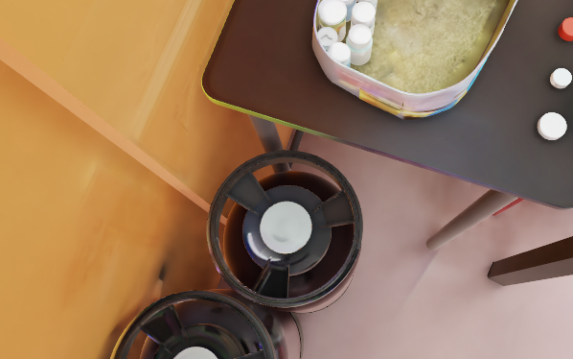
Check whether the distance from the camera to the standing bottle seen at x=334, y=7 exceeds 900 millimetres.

no

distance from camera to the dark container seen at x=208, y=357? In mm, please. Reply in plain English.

821 millimetres or so.

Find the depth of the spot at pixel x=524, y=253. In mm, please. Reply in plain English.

1119 millimetres from the camera.

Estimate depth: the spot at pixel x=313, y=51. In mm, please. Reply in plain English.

It's roughly 727 millimetres from the lens.

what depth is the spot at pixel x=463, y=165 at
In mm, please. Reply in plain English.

It's 678 millimetres away.

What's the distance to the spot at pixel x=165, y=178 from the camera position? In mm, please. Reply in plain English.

Maybe 830 millimetres.

